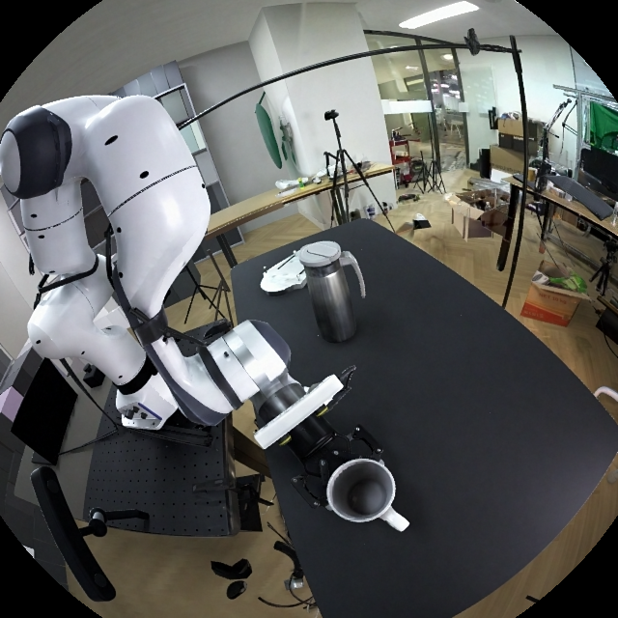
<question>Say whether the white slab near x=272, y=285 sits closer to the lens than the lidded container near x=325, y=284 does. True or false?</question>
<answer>False.</answer>
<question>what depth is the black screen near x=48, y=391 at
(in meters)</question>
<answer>0.551 m.</answer>
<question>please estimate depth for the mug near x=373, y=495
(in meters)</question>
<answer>0.328 m.</answer>
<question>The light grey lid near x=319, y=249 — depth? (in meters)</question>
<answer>0.503 m.</answer>
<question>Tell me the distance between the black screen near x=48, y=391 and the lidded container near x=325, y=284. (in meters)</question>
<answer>1.047 m.</answer>
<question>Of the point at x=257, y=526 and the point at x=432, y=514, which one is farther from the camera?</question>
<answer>The point at x=257, y=526.</answer>
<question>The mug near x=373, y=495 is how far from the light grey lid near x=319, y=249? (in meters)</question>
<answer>0.463 m.</answer>
